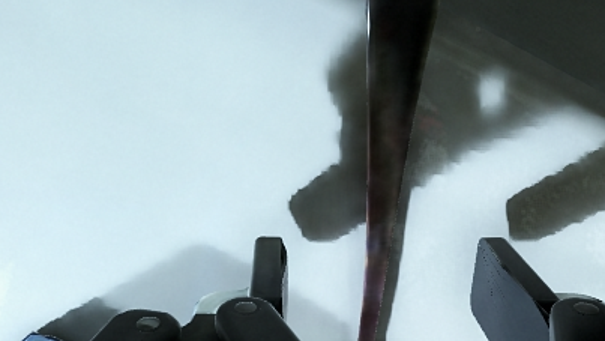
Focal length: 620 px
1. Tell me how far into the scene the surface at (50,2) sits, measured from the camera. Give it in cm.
13.0 cm
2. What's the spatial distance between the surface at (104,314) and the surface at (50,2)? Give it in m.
0.103 m
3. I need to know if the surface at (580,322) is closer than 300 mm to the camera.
yes
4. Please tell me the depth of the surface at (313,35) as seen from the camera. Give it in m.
0.136 m
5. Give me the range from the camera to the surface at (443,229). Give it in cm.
17.5 cm
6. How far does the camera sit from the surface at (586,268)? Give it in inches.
7.4 in
